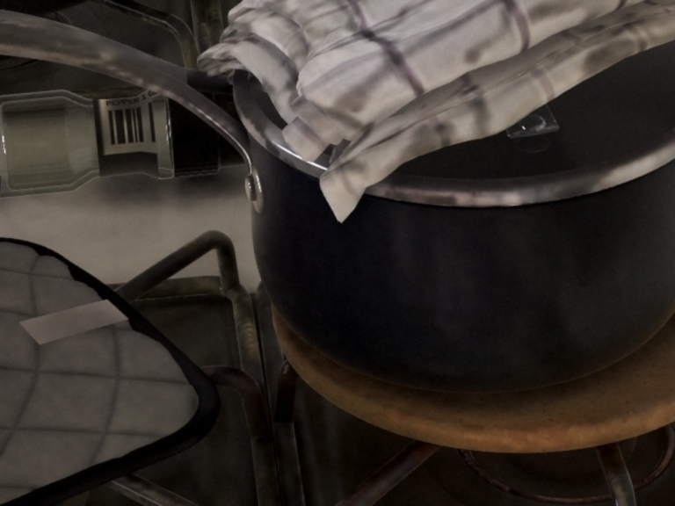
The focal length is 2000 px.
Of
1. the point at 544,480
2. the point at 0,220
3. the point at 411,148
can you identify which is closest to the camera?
the point at 411,148

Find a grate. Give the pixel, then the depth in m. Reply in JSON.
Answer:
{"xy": [229, 283], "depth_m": 0.831}

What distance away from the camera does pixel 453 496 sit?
74.4 centimetres

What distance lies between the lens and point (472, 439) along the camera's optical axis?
2.233ft

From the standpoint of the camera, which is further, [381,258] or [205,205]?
[205,205]

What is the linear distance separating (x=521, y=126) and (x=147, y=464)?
0.17m

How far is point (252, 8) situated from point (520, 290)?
6.51 inches

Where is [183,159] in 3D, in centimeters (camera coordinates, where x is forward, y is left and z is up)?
(90.0, 6.9, 4.2)

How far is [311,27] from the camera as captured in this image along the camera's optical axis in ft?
2.24

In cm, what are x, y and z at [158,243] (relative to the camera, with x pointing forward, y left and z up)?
(88.0, 7.9, 0.4)

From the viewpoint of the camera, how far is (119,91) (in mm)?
984

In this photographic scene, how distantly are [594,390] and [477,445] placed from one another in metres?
0.05

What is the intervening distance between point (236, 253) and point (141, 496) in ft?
0.71

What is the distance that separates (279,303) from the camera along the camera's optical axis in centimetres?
71.1

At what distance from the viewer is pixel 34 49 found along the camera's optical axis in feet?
2.31

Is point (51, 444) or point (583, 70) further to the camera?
point (51, 444)

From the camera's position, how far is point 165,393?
2.305 ft

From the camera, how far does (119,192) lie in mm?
919
